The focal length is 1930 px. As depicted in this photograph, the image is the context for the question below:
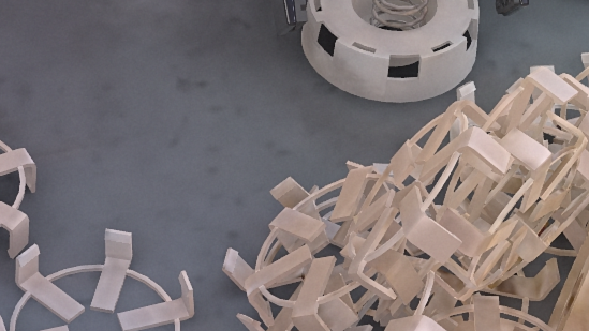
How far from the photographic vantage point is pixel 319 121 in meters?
0.696

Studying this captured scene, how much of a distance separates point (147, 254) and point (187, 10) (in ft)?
0.413

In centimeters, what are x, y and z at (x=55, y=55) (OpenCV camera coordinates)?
(-8.8, -4.1, 71.2)

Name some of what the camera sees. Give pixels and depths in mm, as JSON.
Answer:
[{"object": "white slotted cylinder", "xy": [357, 65], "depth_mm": 698}, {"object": "heaped star insert", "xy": [487, 264], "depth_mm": 585}]

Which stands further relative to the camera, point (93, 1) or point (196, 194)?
point (93, 1)

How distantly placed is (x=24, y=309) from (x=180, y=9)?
15.8 cm

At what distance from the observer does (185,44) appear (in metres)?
0.720

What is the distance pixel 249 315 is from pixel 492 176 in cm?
11.2

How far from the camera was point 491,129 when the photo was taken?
22.78 inches

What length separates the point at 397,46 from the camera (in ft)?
2.287

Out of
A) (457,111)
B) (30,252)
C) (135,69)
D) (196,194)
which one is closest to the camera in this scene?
(457,111)

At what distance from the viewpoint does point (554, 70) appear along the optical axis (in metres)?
0.695

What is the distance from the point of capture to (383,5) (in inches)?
28.92

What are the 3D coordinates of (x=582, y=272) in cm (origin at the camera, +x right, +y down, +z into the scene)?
(9.0, 3.4, 60.2)

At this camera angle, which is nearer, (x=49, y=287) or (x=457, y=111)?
(x=457, y=111)

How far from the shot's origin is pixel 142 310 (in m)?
0.626

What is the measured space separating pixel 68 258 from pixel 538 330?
0.515 feet

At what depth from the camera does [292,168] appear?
2.225 ft
